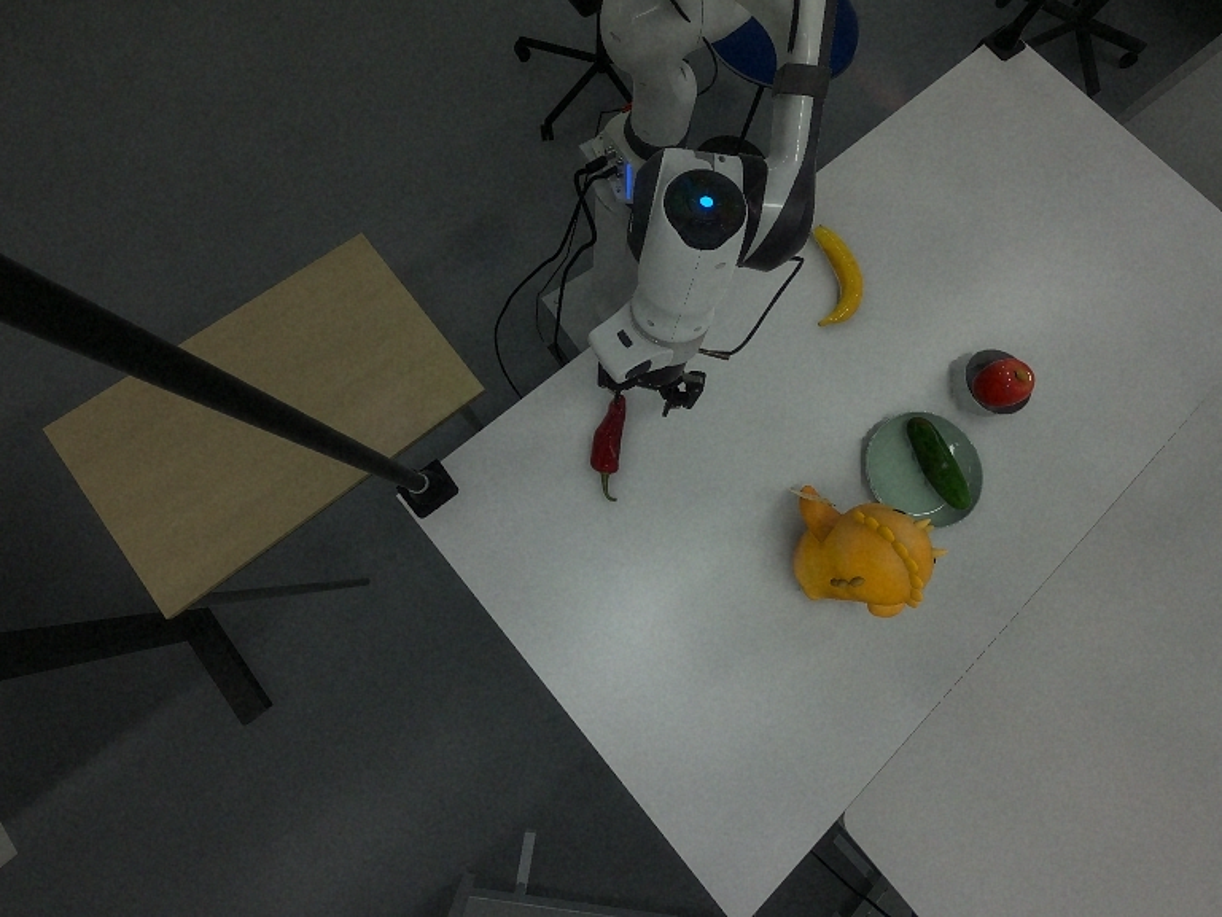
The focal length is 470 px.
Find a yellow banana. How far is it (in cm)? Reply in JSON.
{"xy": [845, 271], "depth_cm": 85.1}
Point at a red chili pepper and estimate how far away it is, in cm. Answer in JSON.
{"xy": [600, 457], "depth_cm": 74.3}
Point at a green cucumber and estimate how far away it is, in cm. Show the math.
Pixel: (917, 429)
Edges: (914, 417), (961, 510)
Span in the image = √((961 - 914)² + (510 - 417)²) = 104 px
True span ≈ 16.9 cm
Depth = focal length · true span / span in the image = 470 · 16.9 / 104 = 76.4 cm
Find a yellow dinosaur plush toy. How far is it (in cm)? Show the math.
Pixel: (867, 550)
Edges: (848, 600), (872, 503)
Span in the image = √((872 - 848)² + (600 - 503)²) = 100 px
True span ≈ 13.1 cm
Depth = focal length · true span / span in the image = 470 · 13.1 / 100 = 61.6 cm
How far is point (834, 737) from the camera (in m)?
0.716
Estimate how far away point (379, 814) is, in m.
1.314
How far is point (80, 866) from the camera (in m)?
1.248
